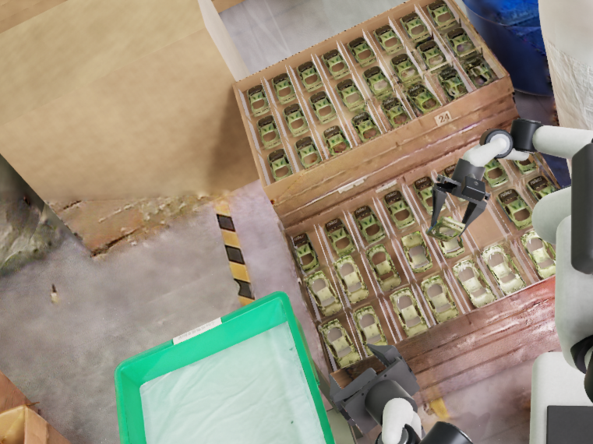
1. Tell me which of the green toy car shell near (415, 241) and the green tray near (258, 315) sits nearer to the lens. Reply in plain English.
The green tray is closest.
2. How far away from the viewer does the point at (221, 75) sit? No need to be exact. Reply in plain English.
Approximately 239 centimeters.
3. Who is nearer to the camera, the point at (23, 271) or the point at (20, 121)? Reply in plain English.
Should be the point at (20, 121).
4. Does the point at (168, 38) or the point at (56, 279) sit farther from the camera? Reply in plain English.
The point at (56, 279) lies farther out.
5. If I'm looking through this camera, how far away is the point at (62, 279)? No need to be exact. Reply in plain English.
274 centimeters, roughly.
